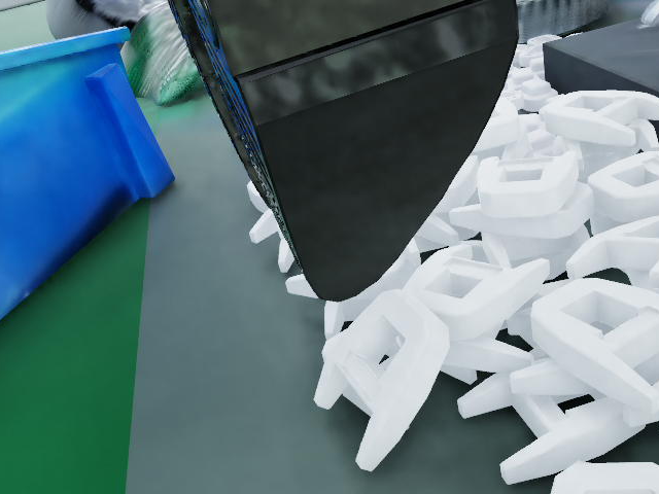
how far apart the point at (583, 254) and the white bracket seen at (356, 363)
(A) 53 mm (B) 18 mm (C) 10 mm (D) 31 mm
(A) 53 mm
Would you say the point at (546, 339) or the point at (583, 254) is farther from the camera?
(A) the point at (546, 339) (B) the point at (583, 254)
(B) the point at (583, 254)
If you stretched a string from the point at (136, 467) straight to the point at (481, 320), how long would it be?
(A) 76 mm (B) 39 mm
(A) 76 mm
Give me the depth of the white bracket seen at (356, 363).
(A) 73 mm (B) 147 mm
(B) 147 mm
